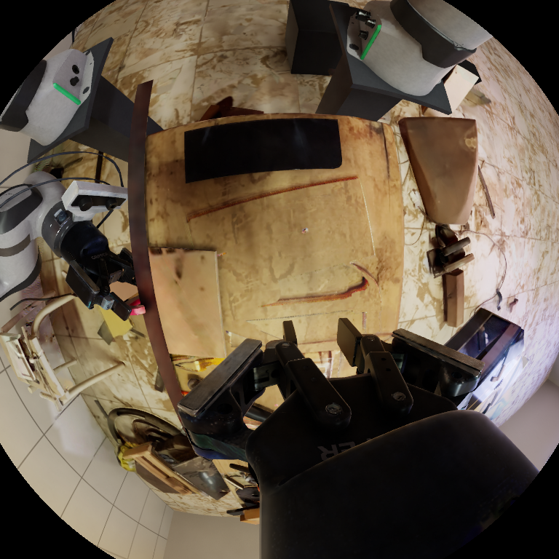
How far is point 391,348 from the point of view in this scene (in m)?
0.116

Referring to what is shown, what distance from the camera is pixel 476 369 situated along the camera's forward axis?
6.8cm

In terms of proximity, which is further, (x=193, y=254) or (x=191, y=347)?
(x=191, y=347)

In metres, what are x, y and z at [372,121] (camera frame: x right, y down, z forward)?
(0.127, -0.216, 0.233)

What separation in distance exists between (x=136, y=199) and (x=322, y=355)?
12.97 inches

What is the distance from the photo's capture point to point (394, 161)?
9.70 inches

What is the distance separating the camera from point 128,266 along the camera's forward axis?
0.957 ft

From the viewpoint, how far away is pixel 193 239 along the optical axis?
0.844ft

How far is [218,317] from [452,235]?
3.384 ft

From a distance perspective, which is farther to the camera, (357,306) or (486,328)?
(486,328)

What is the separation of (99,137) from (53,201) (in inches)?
9.94

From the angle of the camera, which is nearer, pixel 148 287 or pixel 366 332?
pixel 148 287

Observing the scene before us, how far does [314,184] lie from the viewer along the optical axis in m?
0.250

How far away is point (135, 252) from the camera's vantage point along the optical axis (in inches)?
9.58

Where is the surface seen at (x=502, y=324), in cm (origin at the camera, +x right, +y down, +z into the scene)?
(131.8, 26.9, 82.6)

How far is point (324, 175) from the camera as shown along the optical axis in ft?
0.814

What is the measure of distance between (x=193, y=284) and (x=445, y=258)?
3.348 ft
